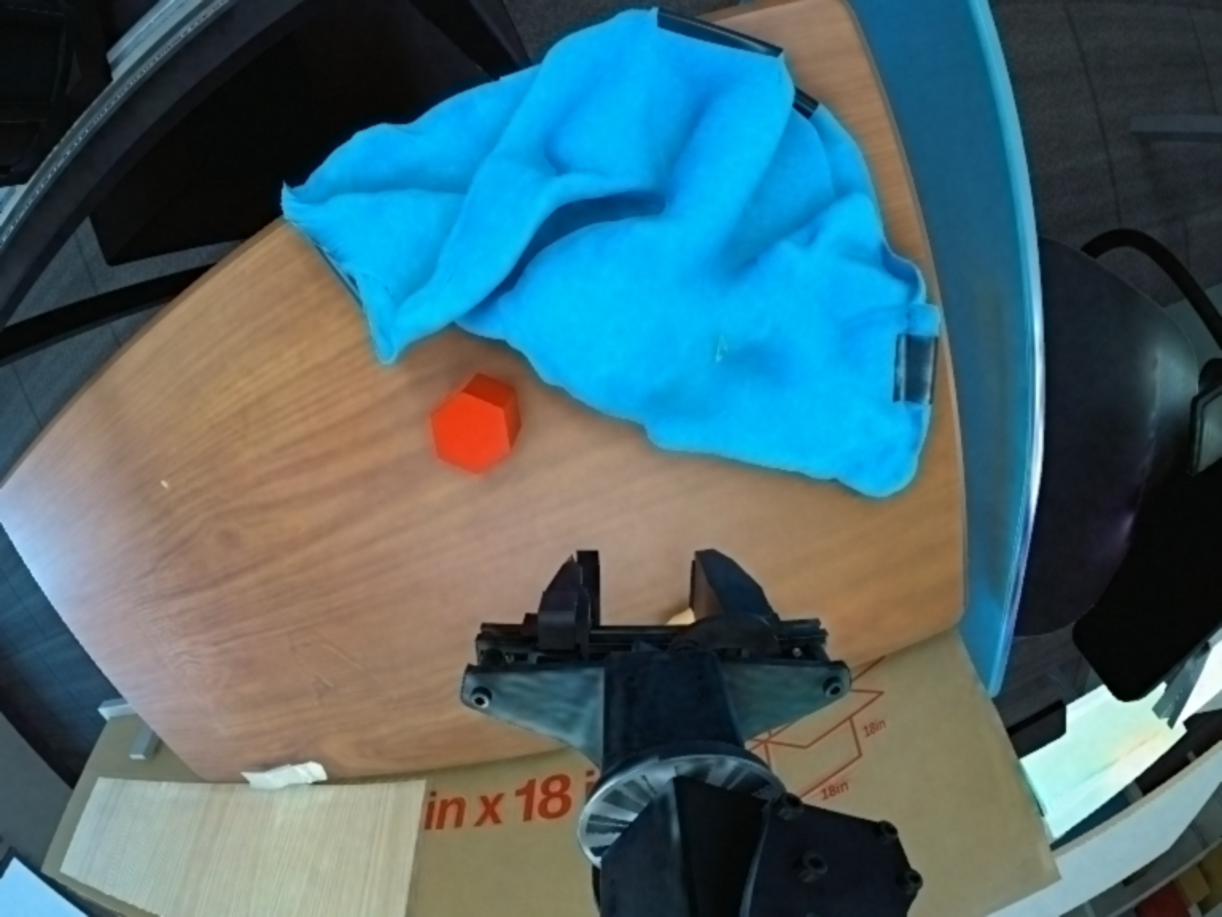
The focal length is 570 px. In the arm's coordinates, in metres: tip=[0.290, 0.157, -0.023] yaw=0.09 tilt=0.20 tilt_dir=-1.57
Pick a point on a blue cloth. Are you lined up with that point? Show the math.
Blue cloth: at (597, 207)
Spot straight below the gripper: (640, 494)
Offset right in the picture ≈ -0.019 m
Offset up in the picture ≈ 0.123 m
Picture right, in the arm's axes = (cos(yaw), sin(yaw)) = (cos(0.09), sin(0.09)) = (0.996, 0.090)
Picture up, in the arm's axes = (-sin(yaw), cos(yaw)) = (-0.090, 0.996)
Move = offset right × picture right + offset up × picture up = -0.019 × (0.996, 0.090) + 0.123 × (-0.090, 0.996) = (-0.030, 0.121) m
New position = tip + move = (0.290, 0.157) + (-0.030, 0.121) = (0.260, 0.278) m
Length of the move = √((-0.030)² + 0.121²) = 0.125 m
Lined up (within 0.02 m)? 0.125 ≥ 0.02, so no
